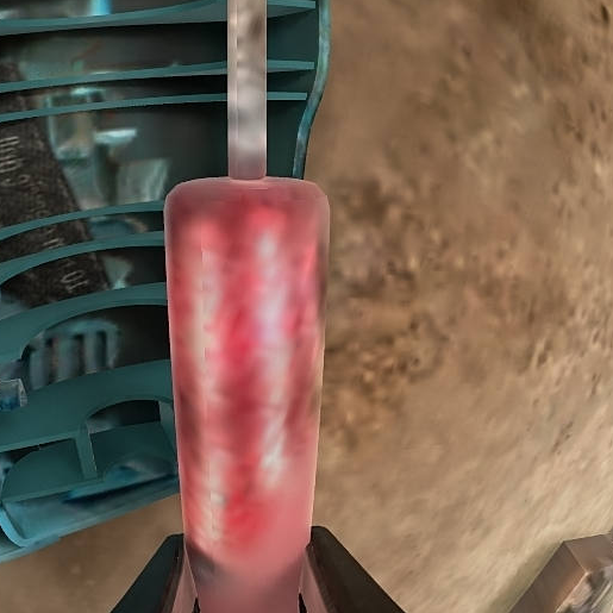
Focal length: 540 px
Under 5 in from the camera, the red screwdriver at [267, 274]? Write 1 for yes and 0 for no.
1
Let me know the depth of point [287, 308]. (in inches) Reply in plain English.
Point [287, 308] is at a depth of 2.6 in.
Verify: point [120, 157] has smaller depth from the camera than point [210, 530]. Write 1 for yes and 0 for no.
0
Say the depth of point [123, 445]. (in inches) Reply in plain English.
The distance from the camera to point [123, 445] is 4.5 in.
Between point [68, 141] and point [173, 358], which is at greater depth? Reply in plain English.
Between point [68, 141] and point [173, 358], the greater distance from the camera belongs to point [68, 141].
Give me the depth of point [24, 496]. (in inches) Reply in plain English.
The estimated depth of point [24, 496] from the camera is 3.8 in.
Compute the norm of the vector from point [173, 358] to the red screwdriver at [267, 274]. (in inches) Reply in plain English.
The distance from point [173, 358] to the red screwdriver at [267, 274] is 0.8 in.
